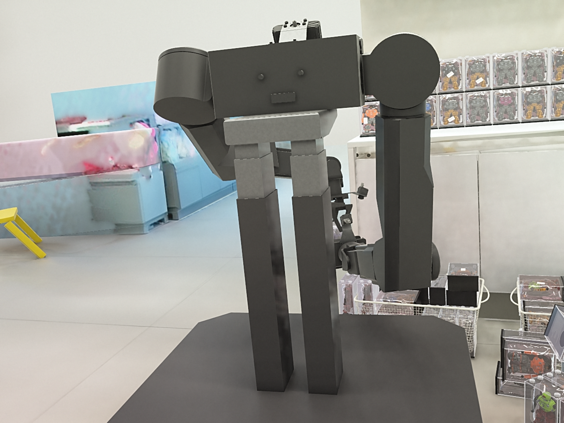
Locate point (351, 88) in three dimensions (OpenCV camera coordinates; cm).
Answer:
(11.6, -20.4, 89.4)

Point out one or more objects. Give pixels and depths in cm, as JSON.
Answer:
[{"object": "case", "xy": [474, 109], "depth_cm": 180.8}]

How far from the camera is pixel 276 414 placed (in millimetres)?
886

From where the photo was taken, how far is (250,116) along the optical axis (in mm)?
930

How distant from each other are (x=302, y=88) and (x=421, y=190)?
0.901 feet

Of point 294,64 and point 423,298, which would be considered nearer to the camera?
point 294,64

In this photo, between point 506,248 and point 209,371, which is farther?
point 506,248

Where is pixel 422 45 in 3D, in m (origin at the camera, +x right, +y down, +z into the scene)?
(0.225, -0.266, 0.863)

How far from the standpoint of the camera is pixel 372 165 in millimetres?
1708

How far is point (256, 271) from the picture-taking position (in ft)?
2.99

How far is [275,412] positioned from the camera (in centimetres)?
89.2

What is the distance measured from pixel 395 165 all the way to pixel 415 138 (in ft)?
0.19

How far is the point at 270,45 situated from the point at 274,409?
0.61 meters

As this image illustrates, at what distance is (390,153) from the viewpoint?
933 millimetres

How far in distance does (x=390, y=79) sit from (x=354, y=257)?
0.52m

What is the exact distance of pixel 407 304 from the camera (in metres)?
1.51

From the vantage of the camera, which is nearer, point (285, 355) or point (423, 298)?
point (285, 355)

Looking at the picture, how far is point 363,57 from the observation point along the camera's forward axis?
89.3 cm
